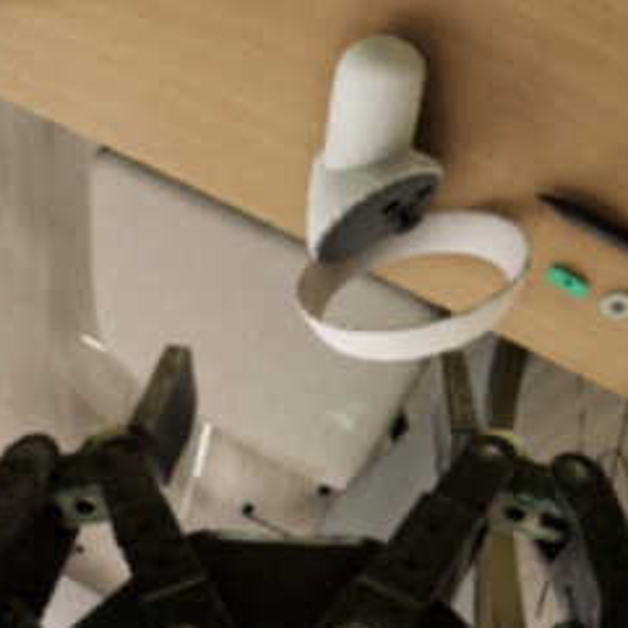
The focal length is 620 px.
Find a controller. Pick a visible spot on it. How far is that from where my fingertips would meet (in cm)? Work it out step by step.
Where the fingertips would meet: pixel (312, 357), depth ≈ 18.1 cm
Controller: pixel (363, 152), depth ≈ 25.9 cm
Ahead = object depth - fingertip depth = 25.9 - 18.1 = 7.8 cm
Right of the fingertips ≈ 1.7 cm
Down from the fingertips ≈ -7.8 cm
Straight-line distance = sqrt(ahead^2 + right^2 + down^2) = sqrt(7.8^2 + 1.7^2 + (-7.8)^2) = 11.2 cm
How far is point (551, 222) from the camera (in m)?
0.296
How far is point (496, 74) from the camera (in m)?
0.258
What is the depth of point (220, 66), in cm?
30.0
